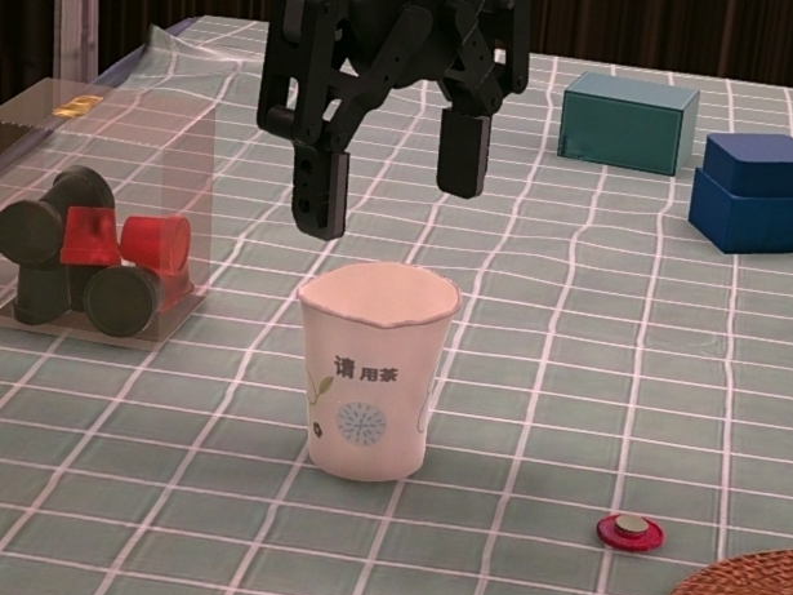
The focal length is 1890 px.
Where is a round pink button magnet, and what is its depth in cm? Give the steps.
Pixel: (644, 534)
Edge pixels: (597, 533), (664, 533)
Apparent span = 664 - 597 = 67 px
Physical span ~ 2.9 cm
Depth = focal length * physical span / apparent span = 1890 * 2.9 / 67 = 81.8 cm
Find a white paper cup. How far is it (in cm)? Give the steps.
Pixel: (401, 314)
Edge pixels: (377, 260), (391, 479)
Apparent span = sqrt((391 - 377)**2 + (479 - 260)**2) = 219 px
Physical span ~ 10.1 cm
Depth = focal length * physical span / apparent span = 1890 * 10.1 / 219 = 87.2 cm
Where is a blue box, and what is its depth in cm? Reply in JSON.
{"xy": [776, 209], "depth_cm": 116.3}
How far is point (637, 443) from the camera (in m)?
0.90
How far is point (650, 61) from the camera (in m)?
2.22
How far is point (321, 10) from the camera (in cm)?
72.0
